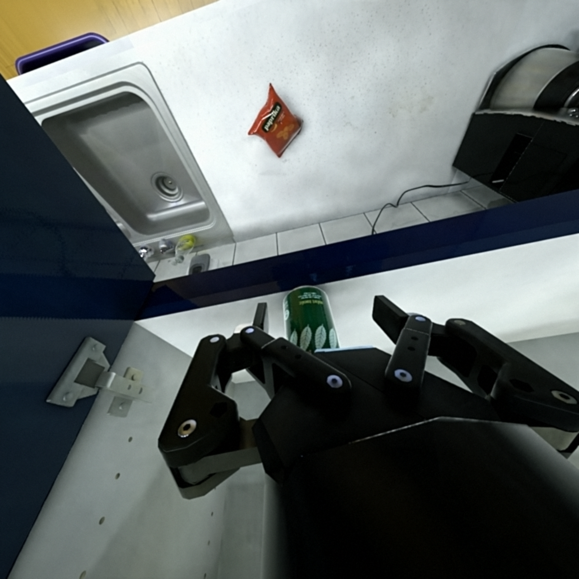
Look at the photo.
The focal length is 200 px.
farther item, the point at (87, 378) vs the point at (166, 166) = point at (166, 166)
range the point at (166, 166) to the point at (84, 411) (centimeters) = 92
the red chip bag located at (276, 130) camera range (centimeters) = 59
